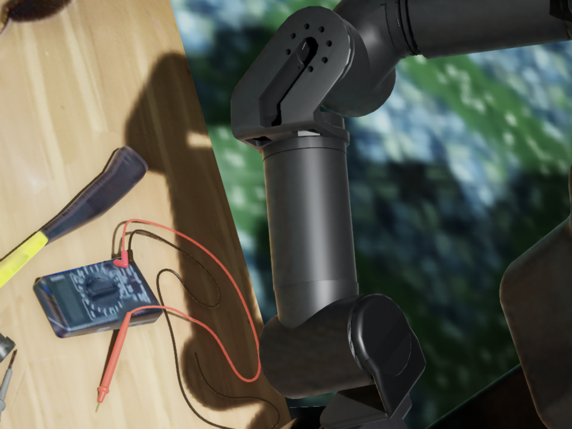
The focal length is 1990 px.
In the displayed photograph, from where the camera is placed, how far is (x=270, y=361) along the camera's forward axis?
1.759 meters

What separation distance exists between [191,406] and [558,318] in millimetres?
426

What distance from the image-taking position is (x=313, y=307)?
1.743m

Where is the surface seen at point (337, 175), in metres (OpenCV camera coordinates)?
(0.046, -0.035, 1.778)

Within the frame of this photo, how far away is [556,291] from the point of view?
68.96 inches

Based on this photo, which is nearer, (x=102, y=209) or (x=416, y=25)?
(x=416, y=25)

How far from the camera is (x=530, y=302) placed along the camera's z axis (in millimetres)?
1781

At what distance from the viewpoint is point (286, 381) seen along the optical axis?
175.7 centimetres

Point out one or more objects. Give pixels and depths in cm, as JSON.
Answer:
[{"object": "grey screwdriver", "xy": [3, 389], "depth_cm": 187.5}, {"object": "multimeter", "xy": [100, 302], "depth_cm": 196.8}]

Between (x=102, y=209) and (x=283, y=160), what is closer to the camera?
(x=283, y=160)

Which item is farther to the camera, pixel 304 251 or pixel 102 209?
pixel 102 209

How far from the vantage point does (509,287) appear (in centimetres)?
180.8

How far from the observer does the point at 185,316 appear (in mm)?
2028

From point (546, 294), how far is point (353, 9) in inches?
12.01

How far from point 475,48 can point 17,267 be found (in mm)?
504

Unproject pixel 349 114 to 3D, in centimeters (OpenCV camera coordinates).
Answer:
(5.9, -9.2, 182.6)

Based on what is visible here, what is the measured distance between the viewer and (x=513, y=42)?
68.47 inches

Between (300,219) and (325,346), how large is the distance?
11.9cm
